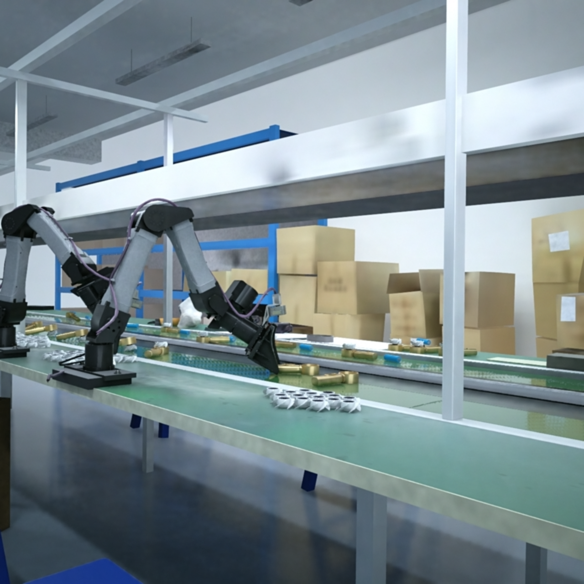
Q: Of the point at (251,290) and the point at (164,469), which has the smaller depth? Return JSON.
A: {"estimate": "point at (251,290)"}
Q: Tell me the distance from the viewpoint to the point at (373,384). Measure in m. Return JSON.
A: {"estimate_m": 1.43}
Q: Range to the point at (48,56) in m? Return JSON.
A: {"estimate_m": 2.28}
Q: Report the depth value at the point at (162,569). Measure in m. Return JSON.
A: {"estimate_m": 2.05}
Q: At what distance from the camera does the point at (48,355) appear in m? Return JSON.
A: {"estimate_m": 1.75}
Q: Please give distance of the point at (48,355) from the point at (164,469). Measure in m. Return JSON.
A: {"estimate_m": 1.56}
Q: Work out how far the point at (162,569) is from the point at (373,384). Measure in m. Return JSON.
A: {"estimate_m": 1.12}
